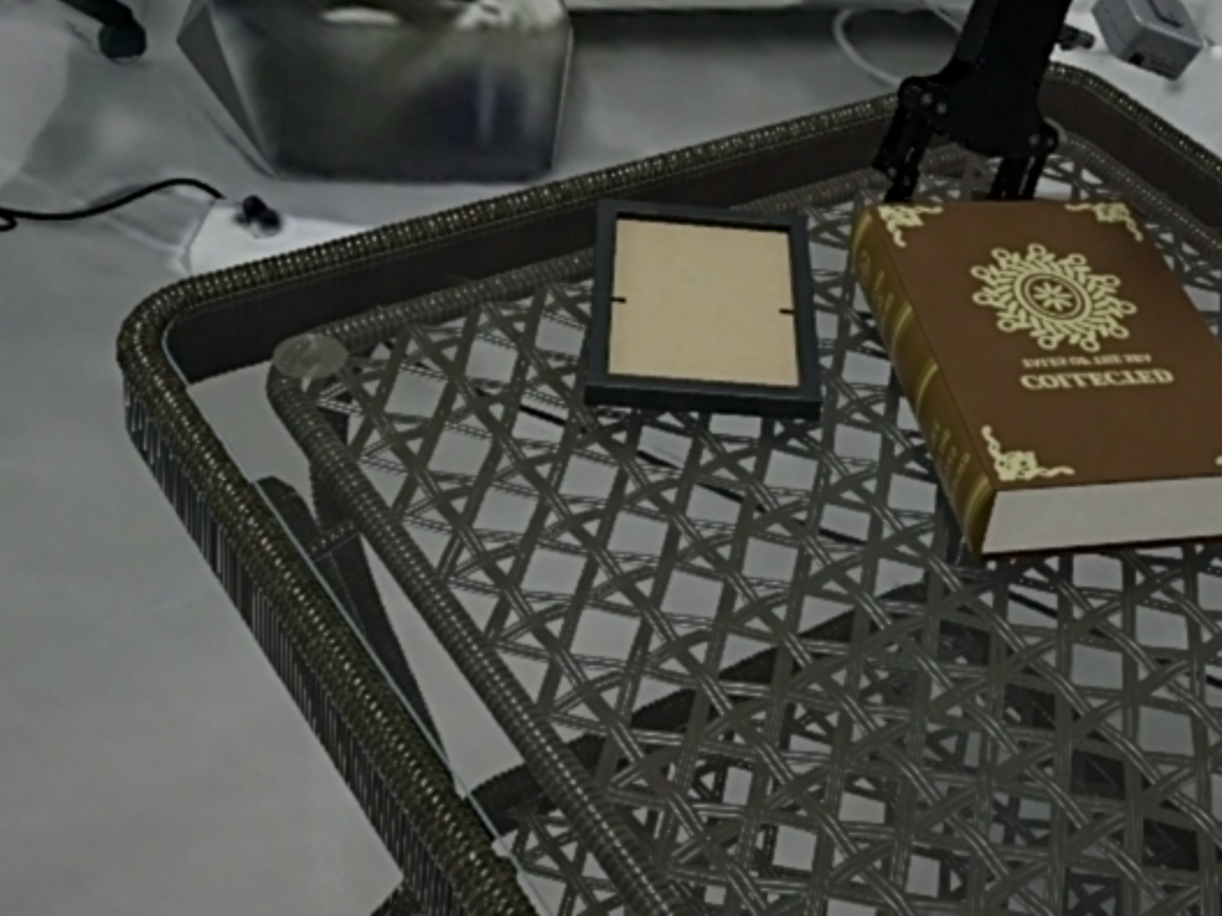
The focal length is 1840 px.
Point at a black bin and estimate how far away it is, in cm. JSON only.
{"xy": [381, 28], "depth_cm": 200.2}
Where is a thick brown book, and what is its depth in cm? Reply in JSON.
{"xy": [998, 316], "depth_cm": 89.2}
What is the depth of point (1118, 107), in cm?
118.8
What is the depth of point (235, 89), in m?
2.070
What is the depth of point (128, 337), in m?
0.851
